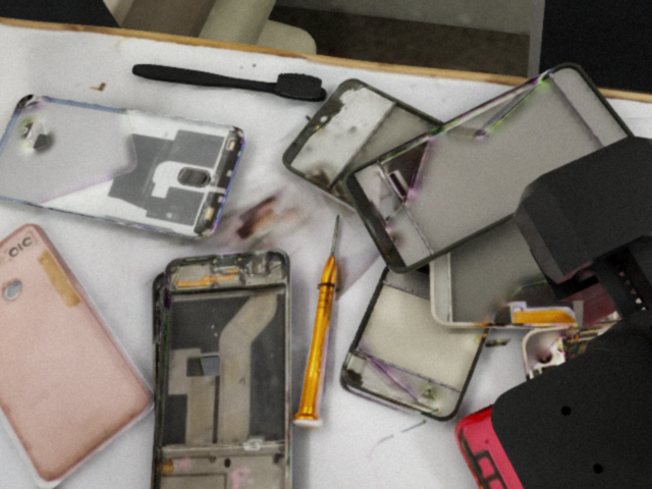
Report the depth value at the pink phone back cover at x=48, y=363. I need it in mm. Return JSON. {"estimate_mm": 496}
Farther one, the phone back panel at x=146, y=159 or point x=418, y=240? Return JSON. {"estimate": "phone back panel at x=146, y=159"}
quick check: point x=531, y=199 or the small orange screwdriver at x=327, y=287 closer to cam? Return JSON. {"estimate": "point x=531, y=199"}
